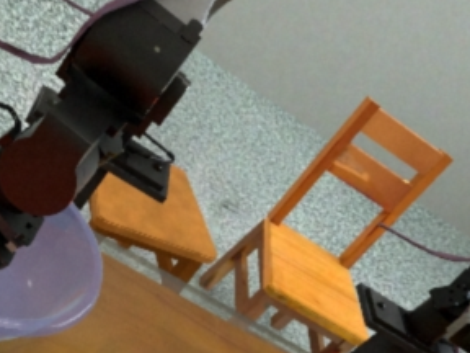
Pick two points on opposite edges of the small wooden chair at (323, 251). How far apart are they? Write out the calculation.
Actual size ≈ 63.8 cm
Edge pixels: (271, 325), (411, 130)
Size in pixels = √((411 - 271)² + (325 - 130)²) = 240 px
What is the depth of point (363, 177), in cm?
157.9
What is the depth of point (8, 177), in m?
0.460
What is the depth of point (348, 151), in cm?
154.5
